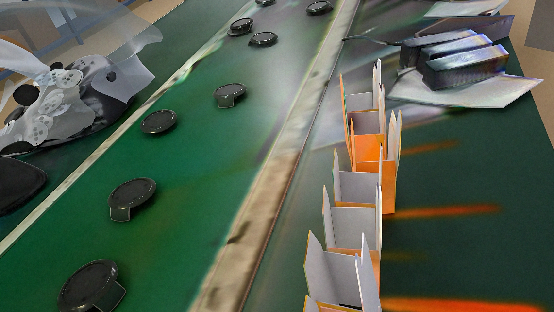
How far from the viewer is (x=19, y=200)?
68.9cm

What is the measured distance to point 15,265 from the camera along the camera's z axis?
570 millimetres

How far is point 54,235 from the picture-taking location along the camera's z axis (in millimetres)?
609

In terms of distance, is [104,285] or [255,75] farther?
[255,75]

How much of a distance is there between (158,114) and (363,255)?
2.219ft

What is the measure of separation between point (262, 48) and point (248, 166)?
1.807ft

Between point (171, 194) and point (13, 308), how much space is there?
0.917ft

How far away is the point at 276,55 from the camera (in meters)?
1.03

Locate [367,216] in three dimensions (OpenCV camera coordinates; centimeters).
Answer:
(10.7, 7.2, 41.8)

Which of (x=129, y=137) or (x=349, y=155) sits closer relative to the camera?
(x=349, y=155)

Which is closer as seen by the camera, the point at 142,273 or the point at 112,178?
the point at 142,273

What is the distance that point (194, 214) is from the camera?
0.59 metres

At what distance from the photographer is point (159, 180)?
677 mm

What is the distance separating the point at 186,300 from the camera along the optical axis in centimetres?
46.6

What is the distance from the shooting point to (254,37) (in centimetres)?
111.9

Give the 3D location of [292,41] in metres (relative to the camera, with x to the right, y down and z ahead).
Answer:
(0.046, -0.354, 1.092)

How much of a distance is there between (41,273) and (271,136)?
45.9 centimetres
